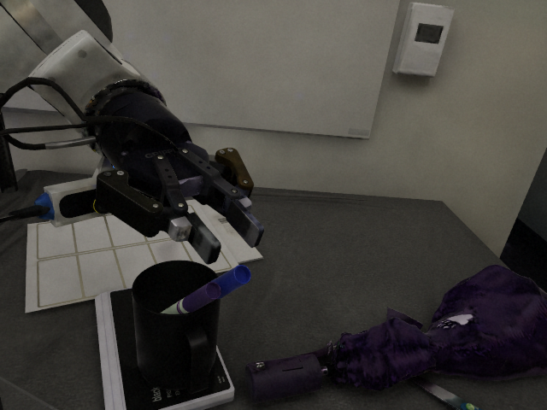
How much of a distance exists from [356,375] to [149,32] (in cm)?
65.6

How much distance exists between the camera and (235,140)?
84.4cm

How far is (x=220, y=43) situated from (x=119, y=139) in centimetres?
47.2

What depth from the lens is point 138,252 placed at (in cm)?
62.3

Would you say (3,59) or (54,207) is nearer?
(3,59)

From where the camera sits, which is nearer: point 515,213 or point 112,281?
point 112,281

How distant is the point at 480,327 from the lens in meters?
0.48

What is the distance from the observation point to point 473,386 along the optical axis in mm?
475

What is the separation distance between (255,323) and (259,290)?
0.213 ft

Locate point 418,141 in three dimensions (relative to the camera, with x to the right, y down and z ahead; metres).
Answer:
(0.306, -0.134, 0.870)

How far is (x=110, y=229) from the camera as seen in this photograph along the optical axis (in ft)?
2.20

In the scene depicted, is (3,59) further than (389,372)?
No

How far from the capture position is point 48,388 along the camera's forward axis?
1.356ft

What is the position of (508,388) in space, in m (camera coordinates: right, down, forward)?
(0.272, 0.213, 0.478)

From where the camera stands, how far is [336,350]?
44.7cm

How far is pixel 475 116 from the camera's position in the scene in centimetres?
85.3

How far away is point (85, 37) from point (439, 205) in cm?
79.3
